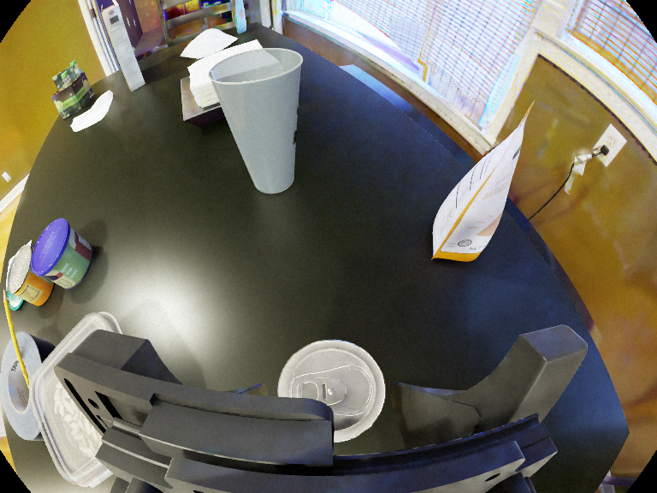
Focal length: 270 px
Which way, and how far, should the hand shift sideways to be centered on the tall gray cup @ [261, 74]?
My estimate is 0.075 m left.
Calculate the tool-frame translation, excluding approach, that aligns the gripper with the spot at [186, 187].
The move is 0.211 m left and 0.094 m up.
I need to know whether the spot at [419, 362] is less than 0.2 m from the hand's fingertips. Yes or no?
Yes.
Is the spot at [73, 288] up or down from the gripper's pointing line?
In the gripper's frame, the vertical direction toward the spot at [73, 288] is down.
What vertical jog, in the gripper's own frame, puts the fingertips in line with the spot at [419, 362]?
In the gripper's own frame, the vertical correction needed to align with the spot at [419, 362] is 0.068 m down.
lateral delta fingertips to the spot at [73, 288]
Roughly 0.379 m left.
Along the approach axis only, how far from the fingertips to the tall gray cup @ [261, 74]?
0.209 m more.
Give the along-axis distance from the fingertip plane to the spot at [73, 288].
The spot at [73, 288] is 0.132 m ahead.
